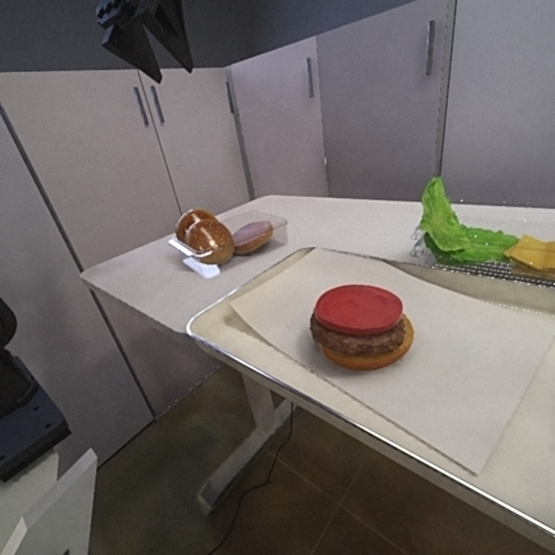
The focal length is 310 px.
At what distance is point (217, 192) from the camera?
4.285 ft

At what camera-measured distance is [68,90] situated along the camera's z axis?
862 millimetres

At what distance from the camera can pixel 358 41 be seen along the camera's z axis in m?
0.871

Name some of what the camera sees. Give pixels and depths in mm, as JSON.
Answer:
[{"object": "green lettuce leaf", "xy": [429, 222], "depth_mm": 389}, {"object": "white paper sheet", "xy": [460, 358], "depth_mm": 288}, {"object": "clear box", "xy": [264, 243], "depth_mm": 569}]

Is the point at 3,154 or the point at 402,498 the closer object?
the point at 3,154

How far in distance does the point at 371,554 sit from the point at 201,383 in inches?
35.81

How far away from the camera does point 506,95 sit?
0.724m

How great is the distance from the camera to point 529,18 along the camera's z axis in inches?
25.53

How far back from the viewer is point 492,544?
0.800 m

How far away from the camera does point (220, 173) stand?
1300 millimetres

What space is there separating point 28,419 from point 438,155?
102.6 cm

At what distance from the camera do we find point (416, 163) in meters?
0.914

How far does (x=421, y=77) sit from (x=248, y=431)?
1.284 m

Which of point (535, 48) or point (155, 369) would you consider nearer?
point (535, 48)

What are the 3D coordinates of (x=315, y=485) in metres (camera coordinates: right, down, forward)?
(0.121, 0.665, 0.988)

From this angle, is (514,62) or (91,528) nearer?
(514,62)

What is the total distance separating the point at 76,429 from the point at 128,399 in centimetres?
18.3

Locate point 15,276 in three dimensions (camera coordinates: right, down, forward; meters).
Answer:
(-0.723, -0.004, 0.850)
